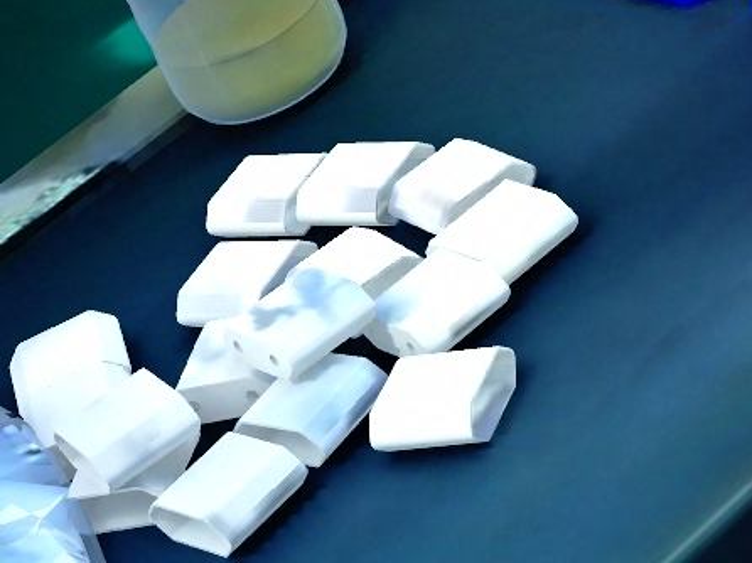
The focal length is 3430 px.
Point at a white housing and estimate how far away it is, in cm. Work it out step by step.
Location: (221, 504)
Endpoints: (177, 541), (278, 445)
Span in the image = √((278 - 177)² + (541 - 445)²) = 139 px
True span ≈ 3.9 cm
Depth = focal length · true span / span in the image = 3430 · 3.9 / 139 = 96.2 cm
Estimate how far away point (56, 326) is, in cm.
102.7
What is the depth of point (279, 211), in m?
1.04
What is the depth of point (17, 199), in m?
1.12
